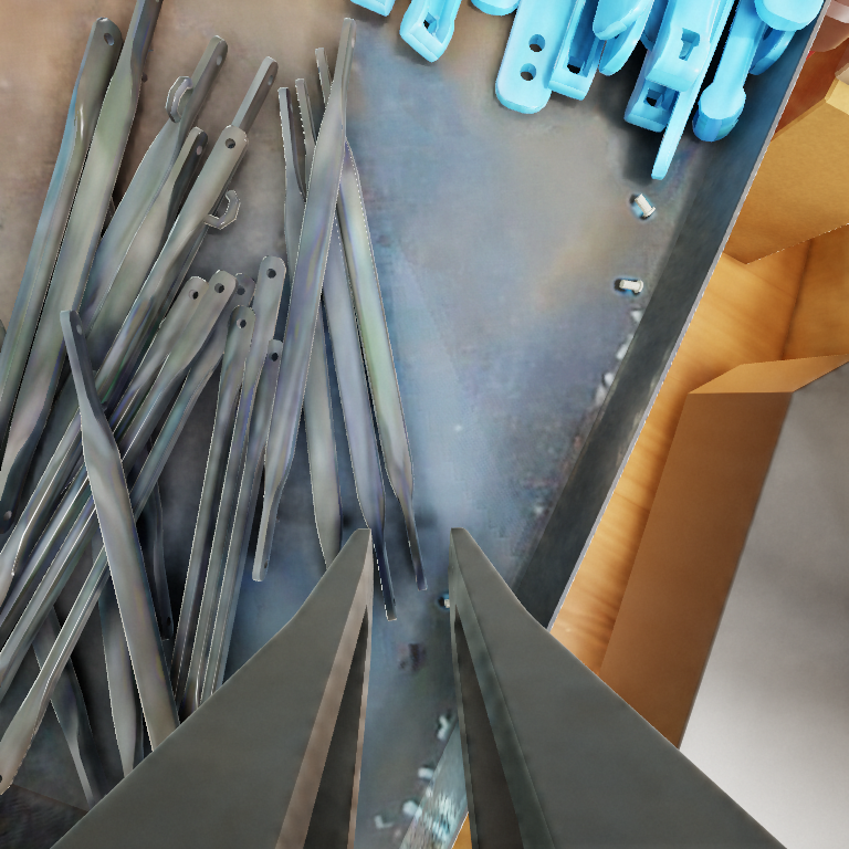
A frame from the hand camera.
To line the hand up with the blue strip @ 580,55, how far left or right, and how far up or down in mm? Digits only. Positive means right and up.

[+38, +89]

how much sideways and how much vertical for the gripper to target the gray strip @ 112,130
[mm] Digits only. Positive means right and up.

[-59, +75]

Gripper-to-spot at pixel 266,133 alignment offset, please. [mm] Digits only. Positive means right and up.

[-30, +74]

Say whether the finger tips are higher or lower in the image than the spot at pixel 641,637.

higher

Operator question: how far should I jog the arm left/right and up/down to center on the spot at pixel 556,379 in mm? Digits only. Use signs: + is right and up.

[+34, +27]

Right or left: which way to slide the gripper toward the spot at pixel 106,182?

left

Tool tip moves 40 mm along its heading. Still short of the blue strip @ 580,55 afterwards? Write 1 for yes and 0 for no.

1

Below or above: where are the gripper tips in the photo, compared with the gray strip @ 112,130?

below

